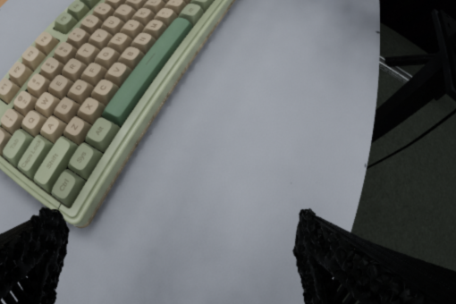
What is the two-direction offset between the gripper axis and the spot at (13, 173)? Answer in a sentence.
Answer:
It's 131mm left and 28mm down in the gripper's frame.
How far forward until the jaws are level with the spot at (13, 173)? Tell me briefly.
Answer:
Close to 80mm.
